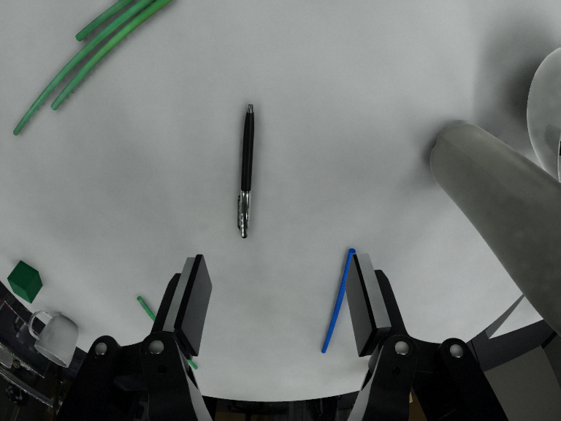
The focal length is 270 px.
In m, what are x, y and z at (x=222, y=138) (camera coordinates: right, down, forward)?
(-0.049, -0.061, 0.220)

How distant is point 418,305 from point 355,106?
0.315 meters

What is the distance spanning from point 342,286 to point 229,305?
156 millimetres

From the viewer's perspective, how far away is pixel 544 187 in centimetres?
10.3

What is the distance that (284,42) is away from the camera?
0.574 feet

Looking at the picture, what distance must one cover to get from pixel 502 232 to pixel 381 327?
0.367ft

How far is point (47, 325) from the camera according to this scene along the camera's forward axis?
39.0 cm

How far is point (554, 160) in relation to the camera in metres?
0.135

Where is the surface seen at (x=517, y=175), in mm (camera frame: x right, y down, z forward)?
(146, -21, 121)

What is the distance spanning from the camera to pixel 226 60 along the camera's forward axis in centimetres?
18.3

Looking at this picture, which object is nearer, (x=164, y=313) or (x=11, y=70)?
(x=164, y=313)

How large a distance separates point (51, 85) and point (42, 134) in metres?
0.066

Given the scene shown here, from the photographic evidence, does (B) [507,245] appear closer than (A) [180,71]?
Yes

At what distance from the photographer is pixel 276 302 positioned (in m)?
0.347

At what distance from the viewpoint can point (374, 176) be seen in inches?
9.38

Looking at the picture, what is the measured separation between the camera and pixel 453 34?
0.158 metres

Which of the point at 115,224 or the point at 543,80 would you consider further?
the point at 115,224
